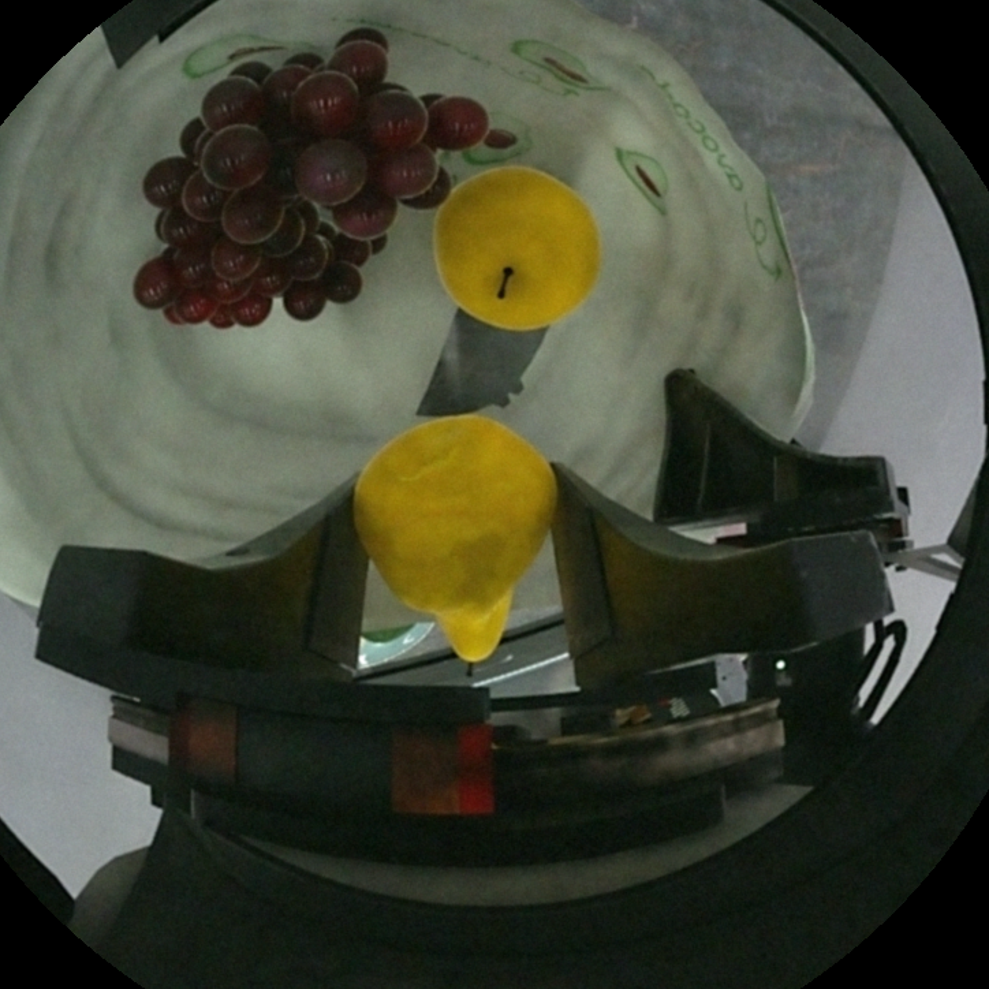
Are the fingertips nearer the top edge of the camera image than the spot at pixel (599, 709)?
yep
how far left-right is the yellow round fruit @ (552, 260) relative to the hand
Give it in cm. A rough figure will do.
4 right
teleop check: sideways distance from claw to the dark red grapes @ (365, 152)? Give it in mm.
23 left
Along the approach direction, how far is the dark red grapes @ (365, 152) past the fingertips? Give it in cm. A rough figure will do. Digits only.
4
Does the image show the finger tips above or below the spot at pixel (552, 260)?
below
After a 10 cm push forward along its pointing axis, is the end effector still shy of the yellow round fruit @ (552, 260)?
nope
